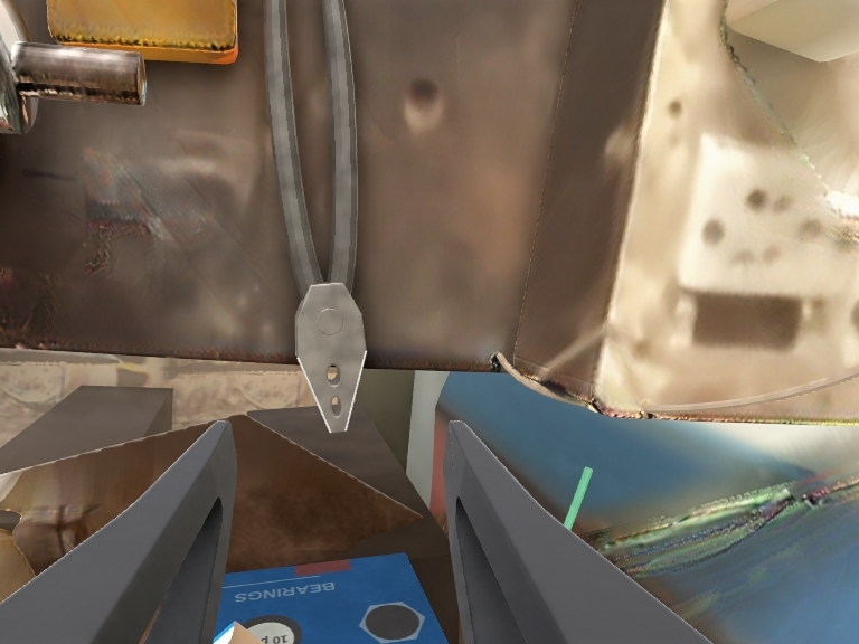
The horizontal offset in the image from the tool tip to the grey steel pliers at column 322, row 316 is 0.8 cm to the left.
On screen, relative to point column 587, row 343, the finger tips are lower.
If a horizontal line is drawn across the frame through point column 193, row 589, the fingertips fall above it.
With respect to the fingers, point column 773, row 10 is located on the right.
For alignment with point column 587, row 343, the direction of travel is right.
